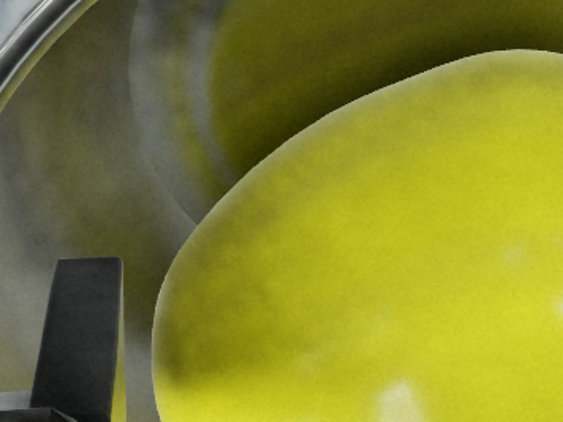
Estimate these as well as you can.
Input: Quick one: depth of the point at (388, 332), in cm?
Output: About 15 cm
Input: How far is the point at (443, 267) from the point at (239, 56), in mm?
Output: About 51 mm
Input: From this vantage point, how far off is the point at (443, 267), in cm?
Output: About 15 cm
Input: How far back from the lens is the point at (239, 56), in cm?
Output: About 19 cm
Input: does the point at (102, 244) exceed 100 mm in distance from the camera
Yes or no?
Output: Yes
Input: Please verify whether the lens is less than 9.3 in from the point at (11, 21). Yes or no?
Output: Yes
